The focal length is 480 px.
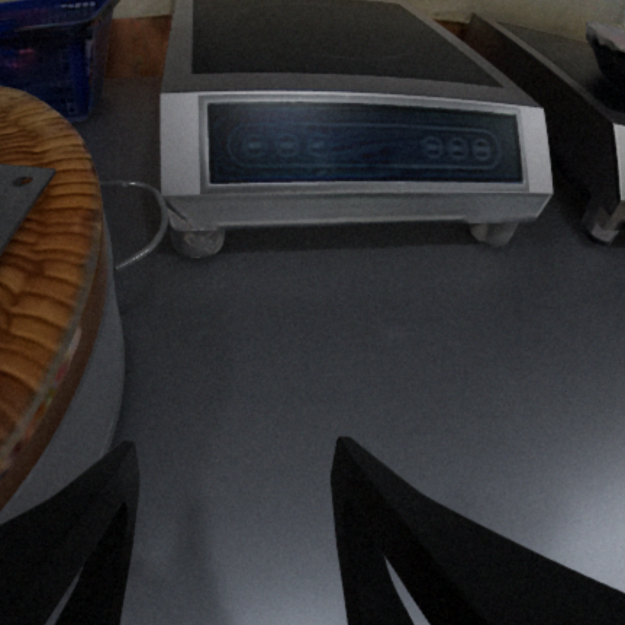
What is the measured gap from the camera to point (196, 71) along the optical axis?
35.0cm

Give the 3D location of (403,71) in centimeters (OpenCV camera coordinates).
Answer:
(9.1, -21.7, 39.8)

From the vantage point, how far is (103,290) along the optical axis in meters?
0.240

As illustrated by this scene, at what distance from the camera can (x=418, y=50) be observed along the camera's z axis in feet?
1.475

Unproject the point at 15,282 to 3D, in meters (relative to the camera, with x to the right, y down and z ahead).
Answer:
(-0.144, -0.012, 0.202)

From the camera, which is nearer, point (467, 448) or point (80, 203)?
point (80, 203)

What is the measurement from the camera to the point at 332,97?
349mm

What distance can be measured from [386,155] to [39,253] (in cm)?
26.7

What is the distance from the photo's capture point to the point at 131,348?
336mm

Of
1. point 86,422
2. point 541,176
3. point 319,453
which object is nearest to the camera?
point 86,422

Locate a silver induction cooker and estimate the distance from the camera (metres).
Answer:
(318, 106), 0.347 metres

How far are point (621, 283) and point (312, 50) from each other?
0.416 m

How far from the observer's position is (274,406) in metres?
0.326

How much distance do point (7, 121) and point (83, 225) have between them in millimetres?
151

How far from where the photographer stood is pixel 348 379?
0.349 metres

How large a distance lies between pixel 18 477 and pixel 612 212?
21.78 inches

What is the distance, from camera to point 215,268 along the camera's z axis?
40.0 cm

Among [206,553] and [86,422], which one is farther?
[206,553]
